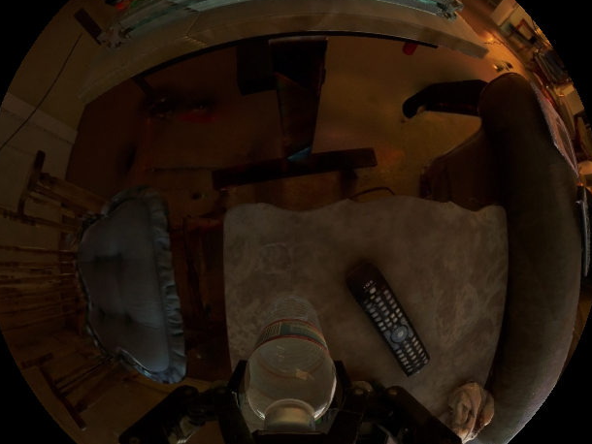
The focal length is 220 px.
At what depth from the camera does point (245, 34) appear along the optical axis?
16.6 centimetres

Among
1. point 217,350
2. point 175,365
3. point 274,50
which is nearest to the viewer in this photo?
point 274,50

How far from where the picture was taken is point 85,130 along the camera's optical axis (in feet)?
2.995

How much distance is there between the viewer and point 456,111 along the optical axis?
932mm

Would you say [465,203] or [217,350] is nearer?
[465,203]

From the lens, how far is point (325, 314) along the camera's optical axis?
0.273m

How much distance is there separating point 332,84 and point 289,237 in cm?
98.5

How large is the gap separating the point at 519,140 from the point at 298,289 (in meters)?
0.502

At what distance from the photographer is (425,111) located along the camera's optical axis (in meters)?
0.923

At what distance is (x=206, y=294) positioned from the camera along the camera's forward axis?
0.830 meters

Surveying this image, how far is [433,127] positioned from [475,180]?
560mm

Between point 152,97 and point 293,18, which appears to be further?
point 152,97

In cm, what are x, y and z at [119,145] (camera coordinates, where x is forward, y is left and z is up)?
(89.6, 102.0, 43.8)

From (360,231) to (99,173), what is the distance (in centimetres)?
142.7

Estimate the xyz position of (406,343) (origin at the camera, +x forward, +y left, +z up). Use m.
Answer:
(0.245, -0.157, -0.174)

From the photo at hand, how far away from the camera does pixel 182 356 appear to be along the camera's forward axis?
37.1 cm

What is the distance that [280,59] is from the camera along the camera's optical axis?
9.03 inches
